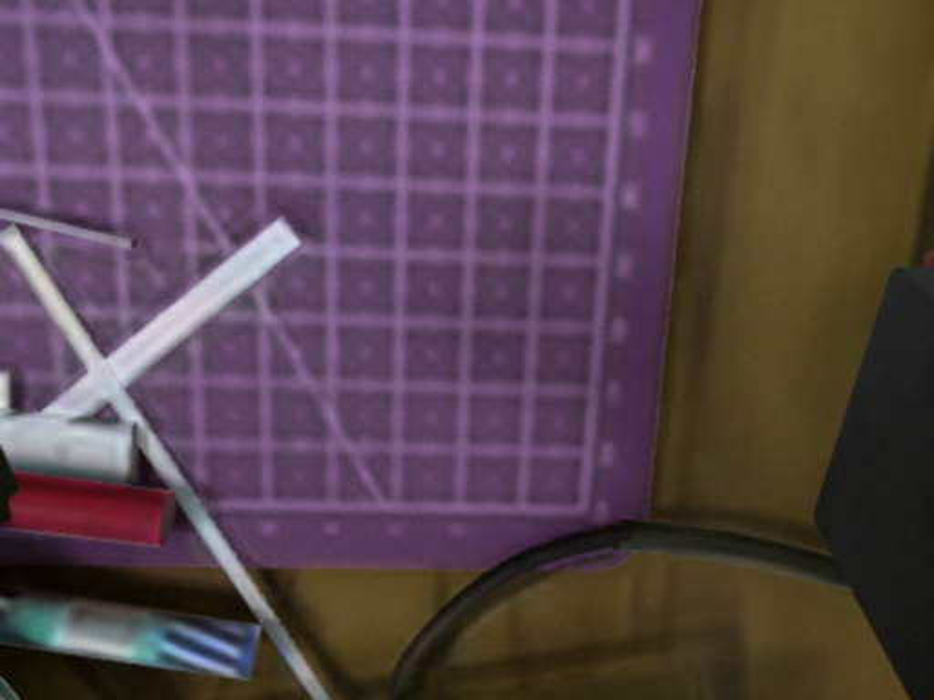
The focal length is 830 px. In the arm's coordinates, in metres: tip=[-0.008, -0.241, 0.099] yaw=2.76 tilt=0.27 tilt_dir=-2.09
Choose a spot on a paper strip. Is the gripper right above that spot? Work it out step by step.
Paper strip: at (39, 219)
Going straight down, the gripper lands at: (419, 276)
Gap right in the image ≈ -0.053 m
Gap up in the image ≈ 0.008 m
Image right, in the arm's axes = (cos(yaw), sin(yaw)) = (cos(2.76), sin(2.76)) = (-0.928, 0.372)
Image up, in the arm's axes = (-sin(yaw), cos(yaw)) = (-0.372, -0.928)
Move = gap right × image right + gap up × image up = -0.053 × (-0.928, 0.372) + 0.008 × (-0.372, -0.928) = (0.046, -0.027) m
Target = tip + move = (-0.008, -0.241) + (0.046, -0.027) = (0.038, -0.268) m
Length of the move = √(0.046² + (-0.027)²) = 0.053 m
Lined up (within 0.02 m)? 0.053 ≥ 0.02, so no
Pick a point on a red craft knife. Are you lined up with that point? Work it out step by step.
Red craft knife: at (35, 498)
Going straight down, the gripper lands at: (419, 276)
Gap right in the image ≈ -0.055 m
Gap up in the image ≈ -0.032 m
Image right, in the arm's axes = (cos(yaw), sin(yaw)) = (cos(2.76), sin(2.76)) = (-0.928, 0.372)
Image up, in the arm's axes = (-sin(yaw), cos(yaw)) = (-0.372, -0.928)
Move = gap right × image right + gap up × image up = -0.055 × (-0.928, 0.372) + (-0.032) × (-0.372, -0.928) = (0.063, 0.009) m
Target = tip + move = (-0.008, -0.241) + (0.063, 0.009) = (0.055, -0.232) m
Length of the move = √(0.063² + 0.009²) = 0.064 m
Lined up (within 0.02 m)? 0.064 ≥ 0.02, so no
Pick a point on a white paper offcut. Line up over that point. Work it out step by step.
White paper offcut: at (250, 257)
Going straight down, the gripper lands at: (419, 276)
Gap right in the image ≈ -0.024 m
Gap up in the image ≈ 0.003 m
Image right, in the arm's axes = (cos(yaw), sin(yaw)) = (cos(2.76), sin(2.76)) = (-0.928, 0.372)
Image up, in the arm's axes = (-sin(yaw), cos(yaw)) = (-0.372, -0.928)
Move = gap right × image right + gap up × image up = -0.024 × (-0.928, 0.372) + 0.003 × (-0.372, -0.928) = (0.021, -0.012) m
Target = tip + move = (-0.008, -0.241) + (0.021, -0.012) = (0.013, -0.253) m
Length of the move = √(0.021² + (-0.012)²) = 0.024 m
Already lined up (within 0.02 m)? 0.024 ≥ 0.02, so no
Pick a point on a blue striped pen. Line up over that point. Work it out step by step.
Blue striped pen: at (145, 646)
Going straight down, the gripper lands at: (419, 276)
Gap right in the image ≈ -0.041 m
Gap up in the image ≈ -0.056 m
Image right, in the arm's axes = (cos(yaw), sin(yaw)) = (cos(2.76), sin(2.76)) = (-0.928, 0.372)
Image up, in the arm's axes = (-sin(yaw), cos(yaw)) = (-0.372, -0.928)
Move = gap right × image right + gap up × image up = -0.041 × (-0.928, 0.372) + (-0.056) × (-0.372, -0.928) = (0.059, 0.037) m
Target = tip + move = (-0.008, -0.241) + (0.059, 0.037) = (0.051, -0.204) m
Length of the move = √(0.059² + 0.037²) = 0.070 m
Already lined up (within 0.02 m)? 0.070 ≥ 0.02, so no
